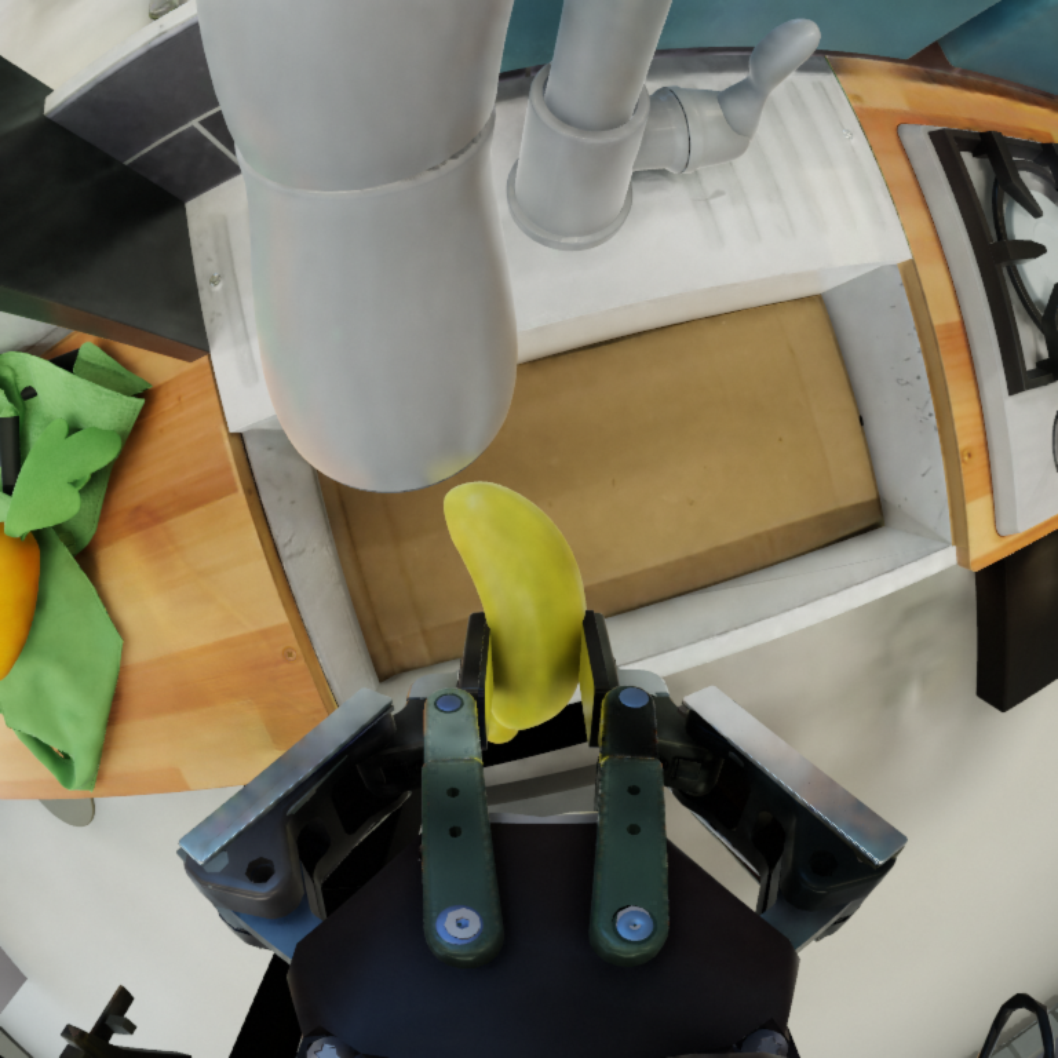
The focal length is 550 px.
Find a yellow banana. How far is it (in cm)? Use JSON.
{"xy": [537, 686], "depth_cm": 15.1}
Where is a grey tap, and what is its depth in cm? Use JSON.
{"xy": [712, 124], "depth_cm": 13.5}
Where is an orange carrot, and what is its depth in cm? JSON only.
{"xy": [54, 503], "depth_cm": 17.1}
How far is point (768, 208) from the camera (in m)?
0.20
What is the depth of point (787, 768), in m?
0.10
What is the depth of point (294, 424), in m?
0.06
